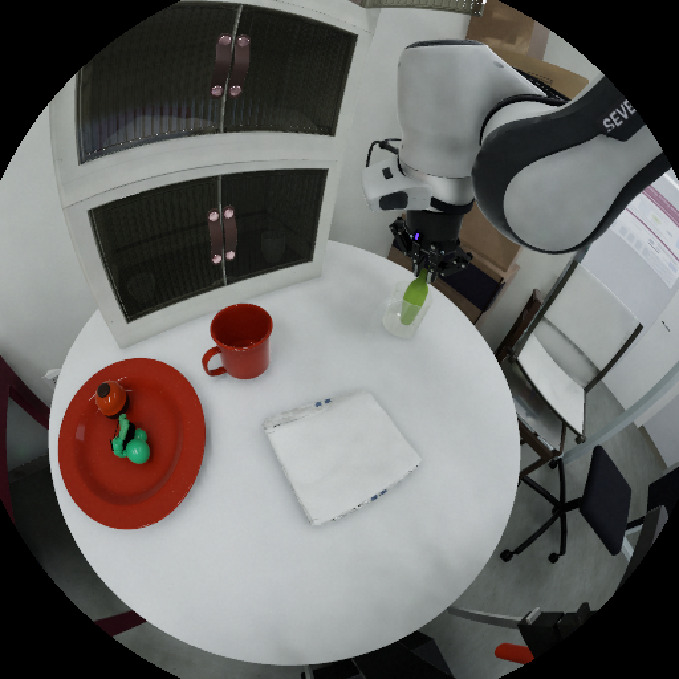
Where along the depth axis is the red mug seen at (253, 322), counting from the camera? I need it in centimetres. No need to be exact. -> Roughly 38cm.
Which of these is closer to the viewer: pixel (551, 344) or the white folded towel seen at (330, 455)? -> The white folded towel seen at (330, 455).
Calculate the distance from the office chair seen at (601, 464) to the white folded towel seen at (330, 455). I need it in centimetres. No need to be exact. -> Roughly 131cm.
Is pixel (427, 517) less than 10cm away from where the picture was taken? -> No.
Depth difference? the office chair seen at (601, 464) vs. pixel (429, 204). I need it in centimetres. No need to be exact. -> Roughly 40cm.
